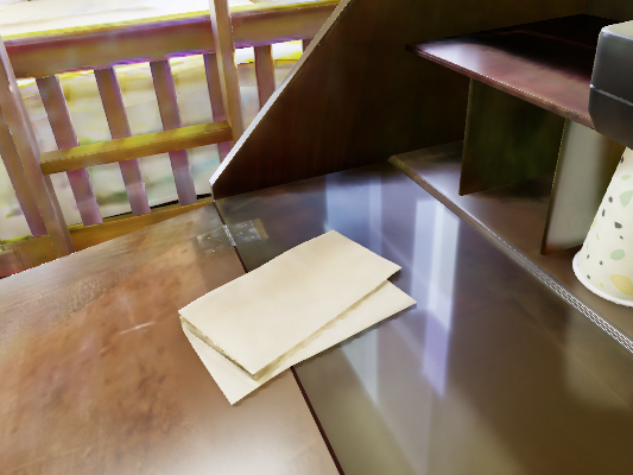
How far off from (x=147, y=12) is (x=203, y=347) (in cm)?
153.4

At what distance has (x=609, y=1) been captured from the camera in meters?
0.626

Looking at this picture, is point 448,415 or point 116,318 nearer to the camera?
point 448,415

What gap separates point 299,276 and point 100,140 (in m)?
0.771

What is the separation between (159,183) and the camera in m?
1.152

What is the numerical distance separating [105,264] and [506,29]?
1.701ft

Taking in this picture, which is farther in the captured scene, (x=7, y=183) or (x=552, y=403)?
(x=7, y=183)

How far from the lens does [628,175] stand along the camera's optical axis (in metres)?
0.383

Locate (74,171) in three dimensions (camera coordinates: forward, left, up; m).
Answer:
(1.034, 0.481, 0.131)

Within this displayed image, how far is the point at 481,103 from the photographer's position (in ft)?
1.693

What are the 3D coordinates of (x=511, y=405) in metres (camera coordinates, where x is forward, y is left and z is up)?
(0.344, -0.124, -0.107)

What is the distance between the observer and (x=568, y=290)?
0.429 metres

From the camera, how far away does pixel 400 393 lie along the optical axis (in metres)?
0.356

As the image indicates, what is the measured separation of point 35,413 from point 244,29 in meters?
0.826

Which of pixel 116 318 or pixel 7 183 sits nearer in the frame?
pixel 116 318

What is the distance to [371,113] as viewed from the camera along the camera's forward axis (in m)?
0.621

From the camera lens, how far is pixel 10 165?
98.7 cm

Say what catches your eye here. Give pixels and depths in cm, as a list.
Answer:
- beige folded paper [227,336]: 39.5 cm
